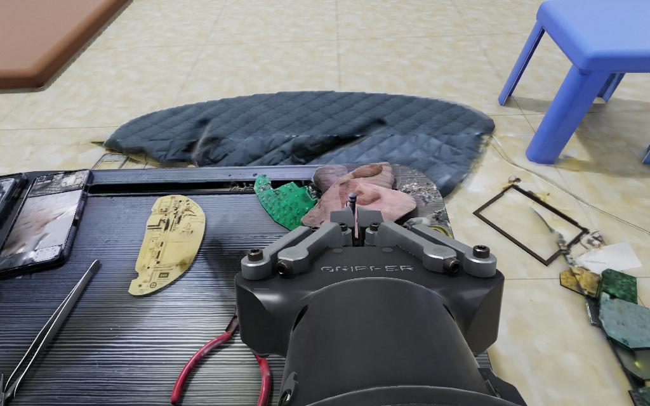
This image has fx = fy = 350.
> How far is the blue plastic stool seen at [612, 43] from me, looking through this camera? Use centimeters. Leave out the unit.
66
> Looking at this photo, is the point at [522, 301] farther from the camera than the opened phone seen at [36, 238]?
Yes
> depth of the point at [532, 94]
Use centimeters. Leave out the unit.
102
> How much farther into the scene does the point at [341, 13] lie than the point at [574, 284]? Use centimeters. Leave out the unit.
85
